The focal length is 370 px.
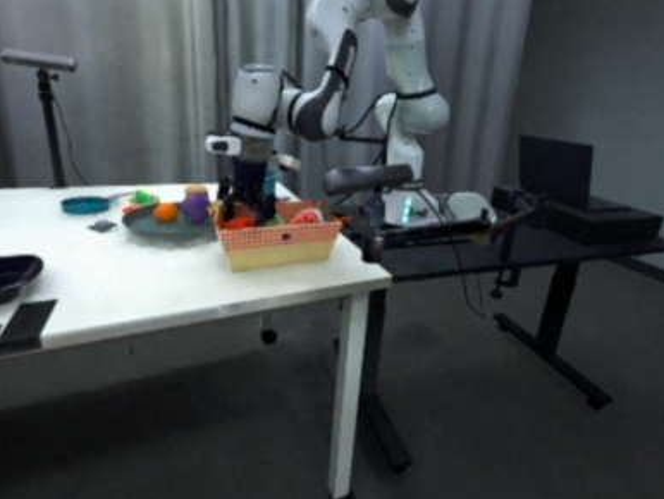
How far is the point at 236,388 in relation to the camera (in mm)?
1550

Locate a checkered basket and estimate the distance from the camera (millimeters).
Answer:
[267,245], 778 millimeters

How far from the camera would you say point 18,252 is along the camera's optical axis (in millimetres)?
823

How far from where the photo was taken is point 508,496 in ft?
3.873

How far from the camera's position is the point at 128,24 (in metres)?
1.586

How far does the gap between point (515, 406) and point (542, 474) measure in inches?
11.21

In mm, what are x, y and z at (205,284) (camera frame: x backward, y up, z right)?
(-735, -59, -235)

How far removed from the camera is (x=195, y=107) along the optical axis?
1788mm

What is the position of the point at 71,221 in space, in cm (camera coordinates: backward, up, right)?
(-100.5, 8.6, -66.5)

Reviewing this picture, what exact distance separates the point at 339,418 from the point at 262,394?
639mm

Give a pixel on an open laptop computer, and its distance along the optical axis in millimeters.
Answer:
(571, 183), 1229 millimeters

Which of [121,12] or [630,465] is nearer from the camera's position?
[630,465]

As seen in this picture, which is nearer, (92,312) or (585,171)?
(92,312)

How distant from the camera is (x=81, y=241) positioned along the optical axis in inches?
34.97

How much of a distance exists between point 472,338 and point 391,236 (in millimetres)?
1557

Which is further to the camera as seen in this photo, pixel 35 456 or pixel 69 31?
pixel 69 31

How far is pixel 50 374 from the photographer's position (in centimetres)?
158.2

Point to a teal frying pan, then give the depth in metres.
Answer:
(83, 202), 1.122 metres

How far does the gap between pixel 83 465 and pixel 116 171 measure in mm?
1197

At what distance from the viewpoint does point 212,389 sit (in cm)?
153.7
